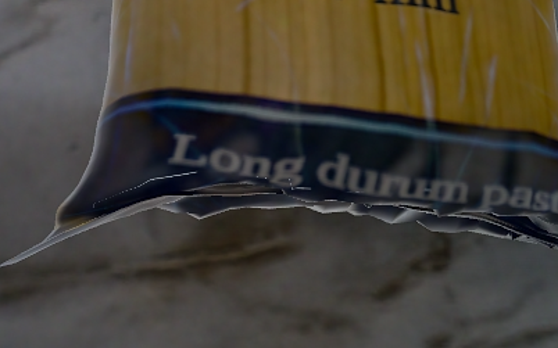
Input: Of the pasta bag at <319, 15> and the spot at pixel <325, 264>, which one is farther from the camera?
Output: the spot at pixel <325, 264>
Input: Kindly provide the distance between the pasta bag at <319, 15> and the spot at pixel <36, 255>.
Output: approx. 0.066 meters
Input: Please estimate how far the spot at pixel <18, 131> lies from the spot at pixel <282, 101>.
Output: approx. 0.067 meters
